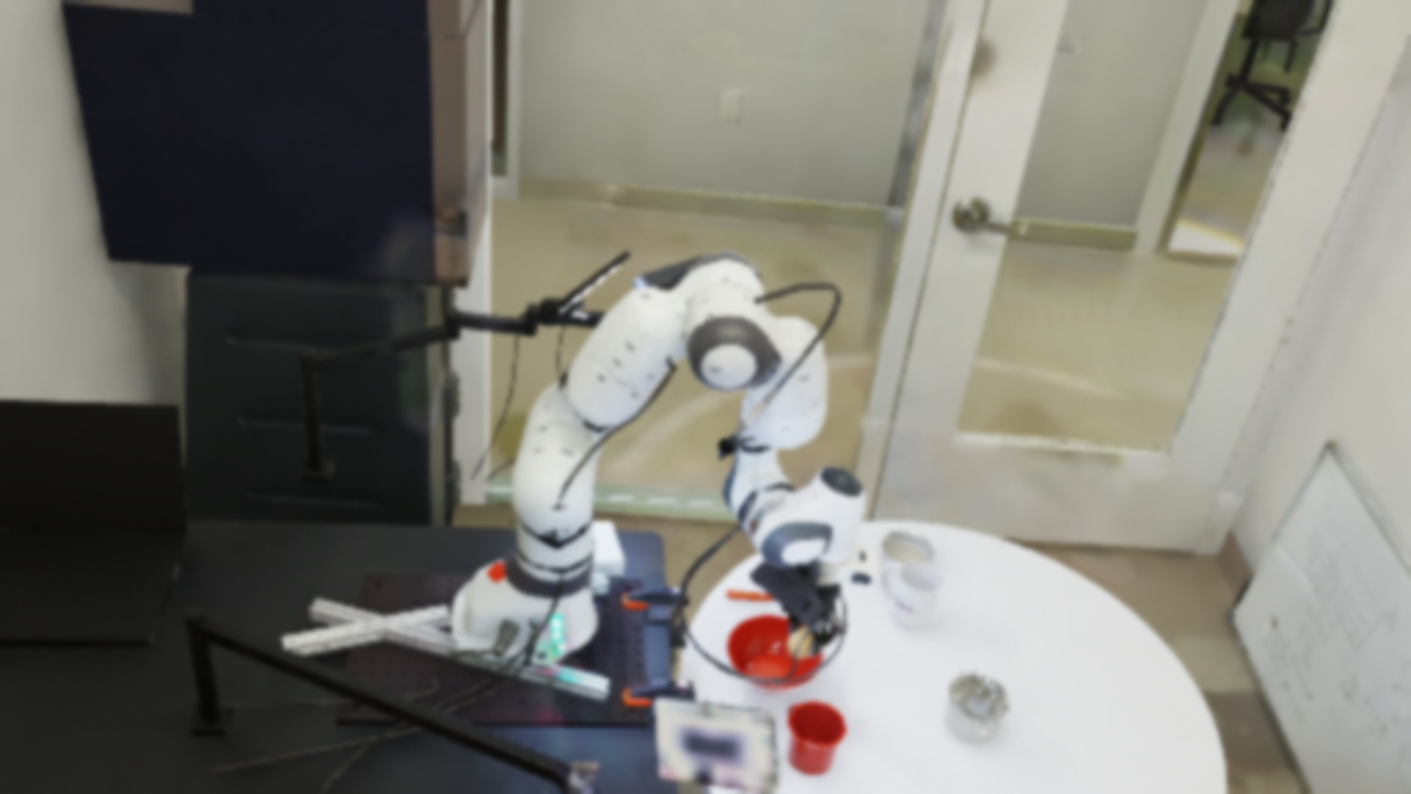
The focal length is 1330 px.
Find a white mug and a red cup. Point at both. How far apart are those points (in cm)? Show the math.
White mug: at (905, 610), depth ≈ 234.5 cm
Red cup: at (822, 729), depth ≈ 212.8 cm
Gap across the image ≈ 22.6 cm
Depth gap = 234.5 − 212.8 = 21.7 cm
Total distance = √(gap across the image² + depth gap²) = √(22.6² + 21.7²) = 31.3 cm
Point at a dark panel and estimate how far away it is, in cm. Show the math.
Location: (180, 166)
Edge pixels: (88, 144), (487, 144)
Apparent size = 487 − 88 = 399 px
True size ≈ 76.7 cm
Distance from the camera = focal length × true size ÷ apparent size = 1330 × 76.7 ÷ 399 = 255.7 cm
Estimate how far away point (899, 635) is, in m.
2.358
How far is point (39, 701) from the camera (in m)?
1.925
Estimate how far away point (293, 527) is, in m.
2.265
